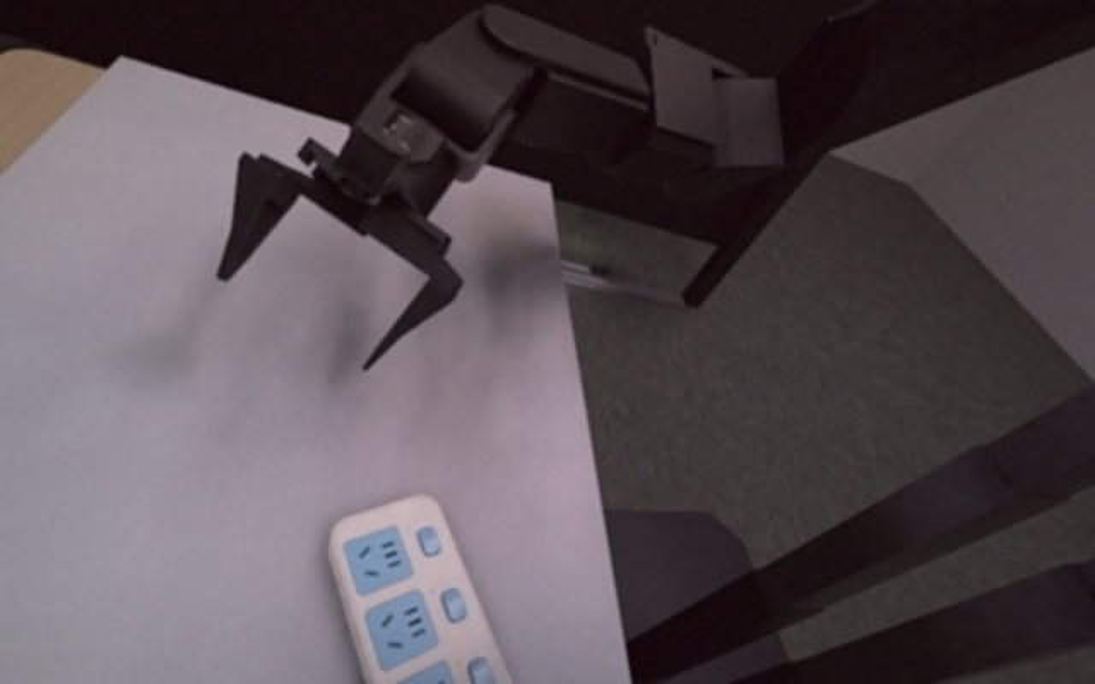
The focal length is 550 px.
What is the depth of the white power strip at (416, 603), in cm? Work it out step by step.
Real size ≈ 7.3 cm
Edge pixels: (349, 625), (471, 586)
Size in the image = √((471 - 349)² + (625 - 586)²) = 128 px
Distance from the camera = focal length × real size / size in the image = 550 × 7.3 / 128 = 31.4 cm
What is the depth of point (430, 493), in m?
0.403
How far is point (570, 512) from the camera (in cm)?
43.7
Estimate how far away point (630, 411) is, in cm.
156.4
